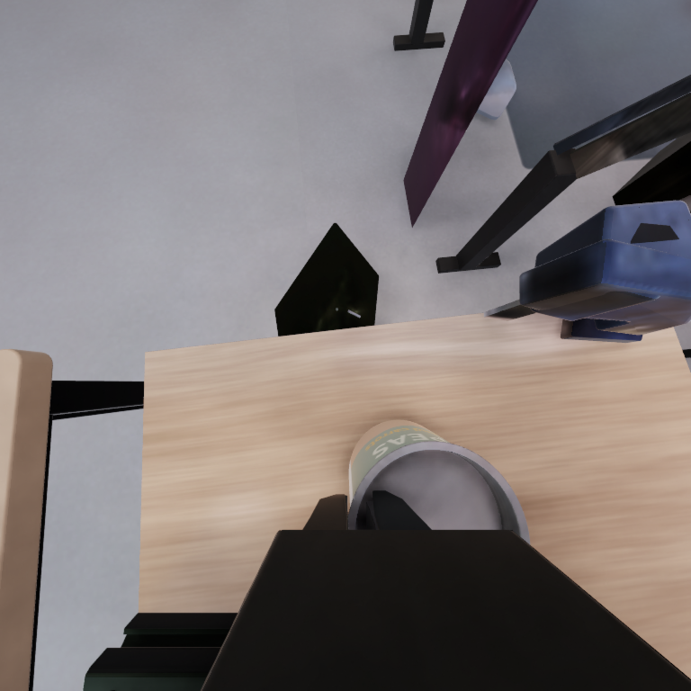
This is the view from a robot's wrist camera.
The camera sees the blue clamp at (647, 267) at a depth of ninety-one millimetres.
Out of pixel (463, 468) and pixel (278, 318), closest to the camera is pixel (463, 468).
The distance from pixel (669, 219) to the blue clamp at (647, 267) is thirty-four millimetres.
